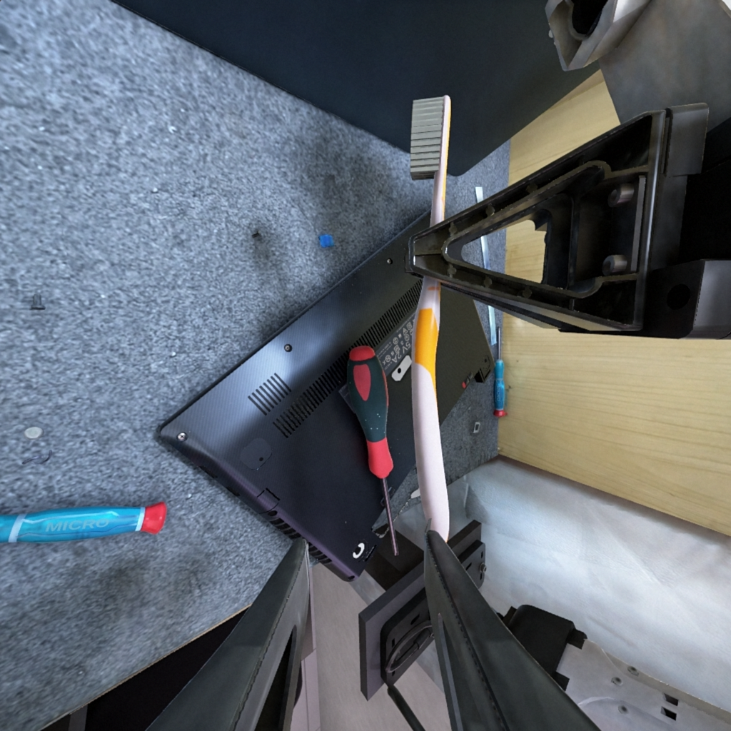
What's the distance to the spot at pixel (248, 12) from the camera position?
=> approx. 15.1 centimetres
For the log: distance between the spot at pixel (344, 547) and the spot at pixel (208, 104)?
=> approx. 32.2 centimetres
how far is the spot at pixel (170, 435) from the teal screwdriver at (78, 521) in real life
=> approx. 5.2 centimetres
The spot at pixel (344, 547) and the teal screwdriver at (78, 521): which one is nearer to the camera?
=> the teal screwdriver at (78, 521)
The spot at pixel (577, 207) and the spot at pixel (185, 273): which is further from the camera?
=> the spot at pixel (185, 273)
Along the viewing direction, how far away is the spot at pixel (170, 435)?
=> approx. 16.0 centimetres
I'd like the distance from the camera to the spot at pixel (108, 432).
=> approx. 15.3 centimetres
